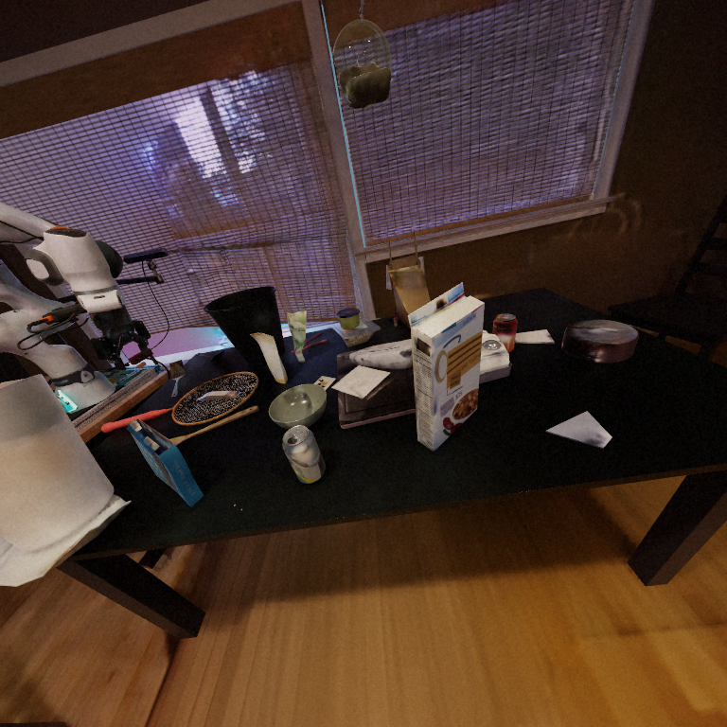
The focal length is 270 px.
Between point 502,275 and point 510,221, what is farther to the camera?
point 502,275

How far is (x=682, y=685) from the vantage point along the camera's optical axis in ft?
2.33

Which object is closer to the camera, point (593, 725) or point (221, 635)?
point (593, 725)

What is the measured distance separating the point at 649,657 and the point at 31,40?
326.7cm

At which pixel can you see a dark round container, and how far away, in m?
(612, 348), 0.702 m

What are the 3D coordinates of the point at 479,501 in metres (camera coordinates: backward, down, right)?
(-0.492, 0.256, 0.215)

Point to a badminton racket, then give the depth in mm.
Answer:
[107,429], 898 mm

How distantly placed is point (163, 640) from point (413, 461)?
4.204 feet

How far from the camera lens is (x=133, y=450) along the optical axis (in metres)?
0.80

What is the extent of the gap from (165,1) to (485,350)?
1971 mm

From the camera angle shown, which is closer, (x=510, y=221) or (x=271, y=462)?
(x=271, y=462)

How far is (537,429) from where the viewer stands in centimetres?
58.8

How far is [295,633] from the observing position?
3.118ft

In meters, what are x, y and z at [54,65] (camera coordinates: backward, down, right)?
(-1.213, -1.362, -1.414)

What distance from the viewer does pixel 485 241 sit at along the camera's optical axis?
5.463 ft

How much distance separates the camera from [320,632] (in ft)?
3.08

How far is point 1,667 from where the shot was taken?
1.03m

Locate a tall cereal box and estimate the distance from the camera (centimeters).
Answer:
(452,352), 50.4 centimeters

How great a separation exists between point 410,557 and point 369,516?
2.566ft

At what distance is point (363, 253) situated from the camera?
5.344 feet
